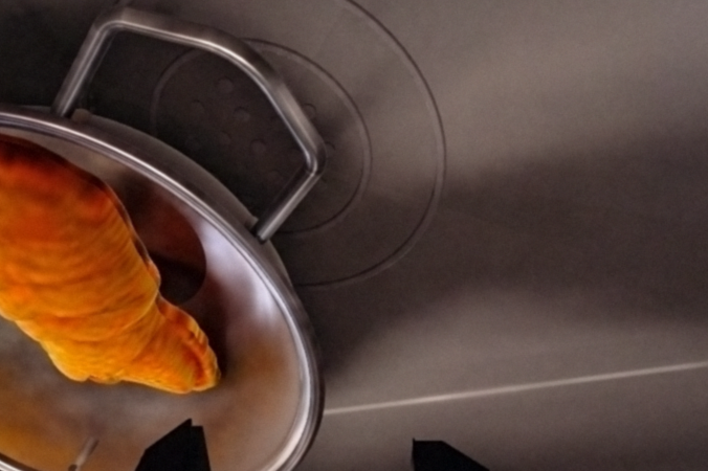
<question>How far is it, along the gripper's heading, from the fingertips to the orange-yellow toy? Measure in cm.</question>
<answer>approximately 2.0 cm</answer>
<question>Does the extended centerline of the gripper come within 2.4 cm of the orange-yellow toy?</question>
<answer>nope</answer>
